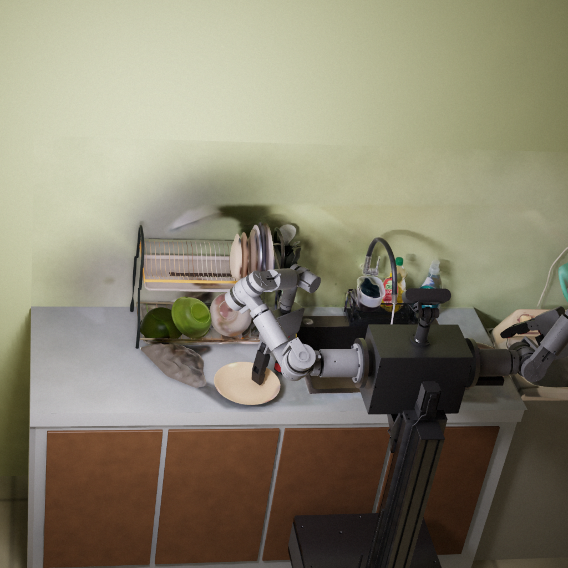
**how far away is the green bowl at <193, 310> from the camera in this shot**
15.0 ft

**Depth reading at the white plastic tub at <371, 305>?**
15.8 ft

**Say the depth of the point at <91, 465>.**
14.5 ft

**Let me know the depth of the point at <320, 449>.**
15.0 ft

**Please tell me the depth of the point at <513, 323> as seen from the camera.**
16.2 ft

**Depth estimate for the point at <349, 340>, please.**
16.1 ft

